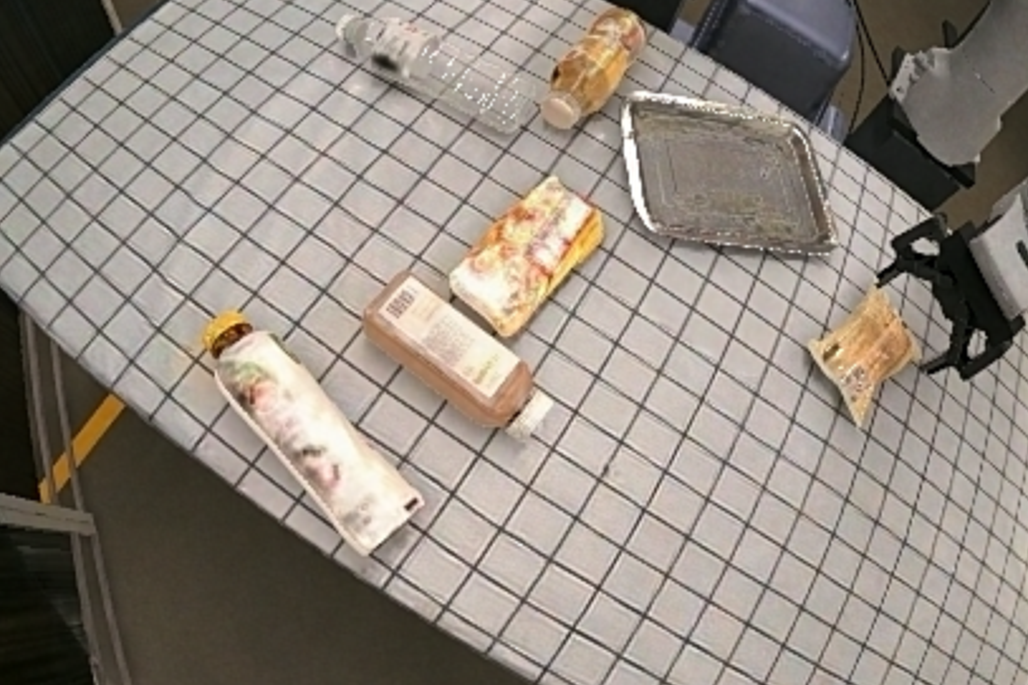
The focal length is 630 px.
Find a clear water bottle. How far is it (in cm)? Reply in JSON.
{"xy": [440, 79], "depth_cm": 59.3}
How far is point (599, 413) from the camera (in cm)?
51.5
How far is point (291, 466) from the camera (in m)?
0.44
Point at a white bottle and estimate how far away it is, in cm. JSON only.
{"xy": [344, 489], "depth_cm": 41.9}
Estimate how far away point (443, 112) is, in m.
0.63
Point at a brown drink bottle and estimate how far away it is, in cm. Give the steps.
Location: (450, 362)
Endpoints: (377, 295), (517, 406)
Size in the image = √((517 - 377)² + (406 - 295)²) = 179 px
True size ≈ 13.6 cm
Distance = focal length × true size / size in the image = 630 × 13.6 / 179 = 47.9 cm
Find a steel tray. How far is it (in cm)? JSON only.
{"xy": [738, 175], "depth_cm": 62.4}
